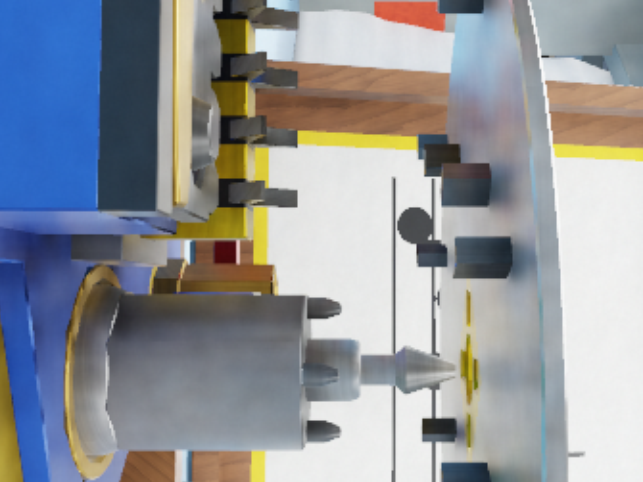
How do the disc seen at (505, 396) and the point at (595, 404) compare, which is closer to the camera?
The disc seen at (505, 396)
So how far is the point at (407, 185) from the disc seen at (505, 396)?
16.6 cm
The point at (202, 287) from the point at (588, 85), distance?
14.5 cm
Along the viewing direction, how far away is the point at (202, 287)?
18.7 cm
